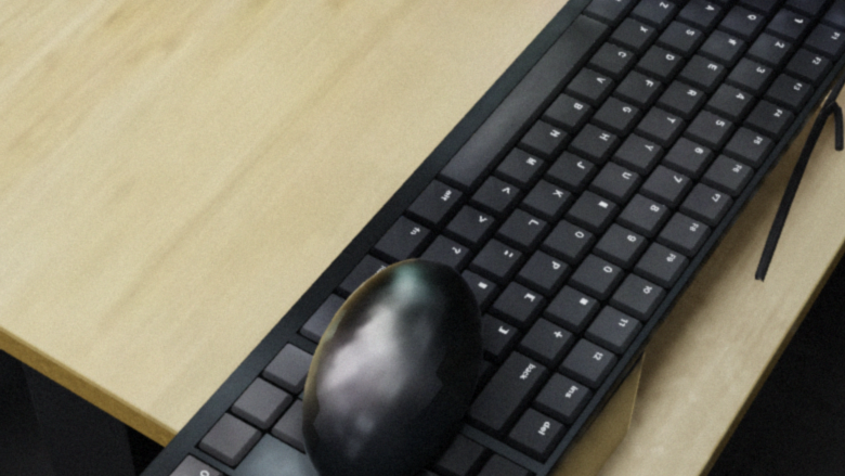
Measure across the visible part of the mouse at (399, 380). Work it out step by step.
Real size ≈ 6.0 cm
Edge pixels: (319, 341), (464, 413)
Size in the image = √((464 - 319)² + (413 - 341)²) = 162 px
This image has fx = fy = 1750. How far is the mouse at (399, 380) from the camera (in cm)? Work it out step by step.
Depth = focal length · real size / size in the image = 1750 · 6.0 / 162 = 64.8 cm
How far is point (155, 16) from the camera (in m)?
0.87
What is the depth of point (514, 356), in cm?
67.3
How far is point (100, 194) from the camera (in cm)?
79.6
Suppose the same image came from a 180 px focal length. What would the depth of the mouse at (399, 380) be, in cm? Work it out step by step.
Depth = focal length · real size / size in the image = 180 · 6.0 / 162 = 6.7 cm
